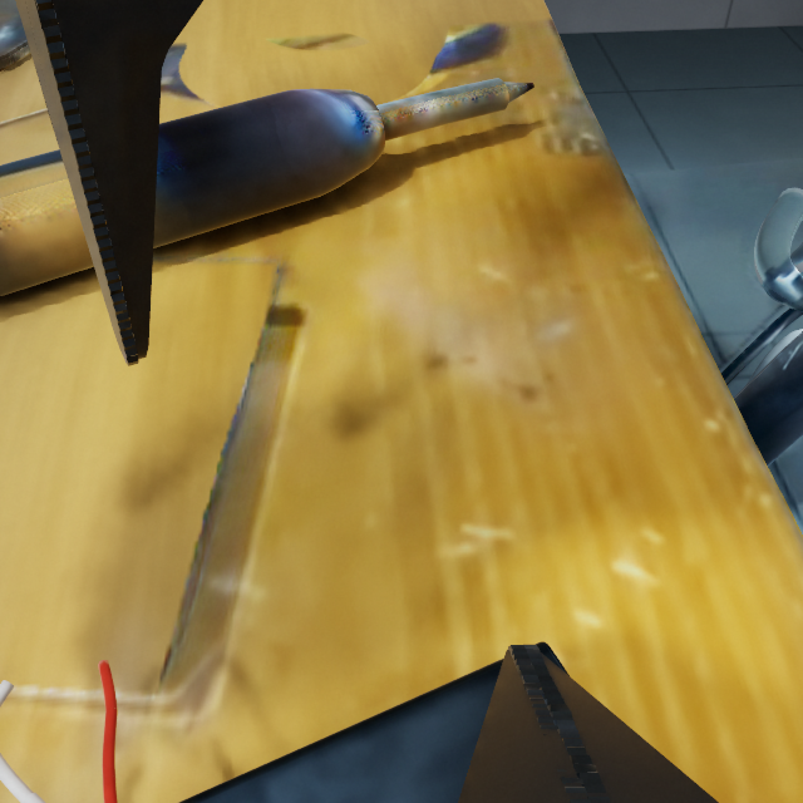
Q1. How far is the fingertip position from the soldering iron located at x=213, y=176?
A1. I estimate 11.7 cm.

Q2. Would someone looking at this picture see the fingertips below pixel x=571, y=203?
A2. Yes.

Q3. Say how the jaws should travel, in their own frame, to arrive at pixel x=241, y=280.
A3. 3.7 cm left, 2.0 cm up and 10.0 cm forward in the gripper frame.

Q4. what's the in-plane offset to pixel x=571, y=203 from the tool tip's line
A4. Approximately 2.5 cm right and 3.2 cm up.

